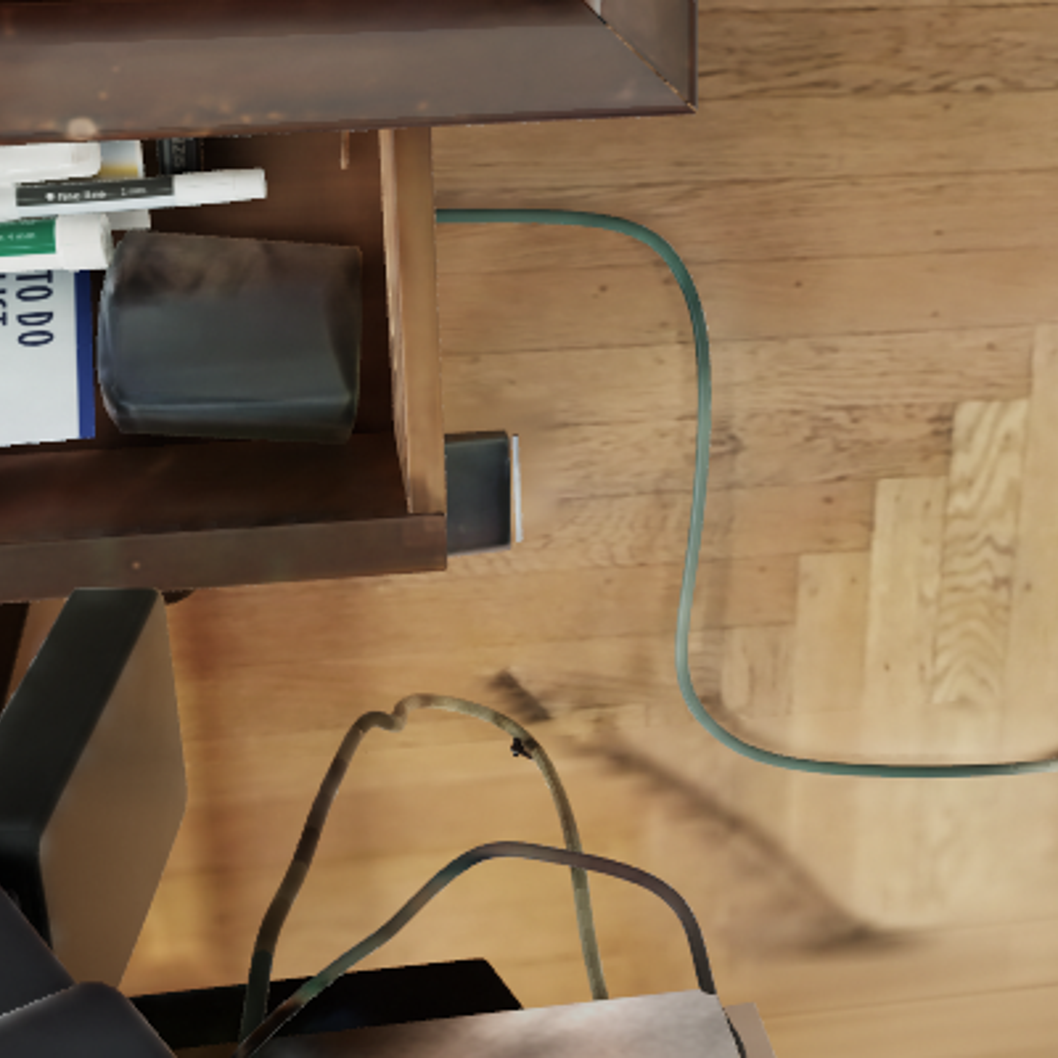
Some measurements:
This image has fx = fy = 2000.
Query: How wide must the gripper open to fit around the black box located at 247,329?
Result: Measured across, the black box located at 247,329 comes to 8.2 centimeters.
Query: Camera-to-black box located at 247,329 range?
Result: The estimated depth of the black box located at 247,329 from the camera is 63.7 centimeters.
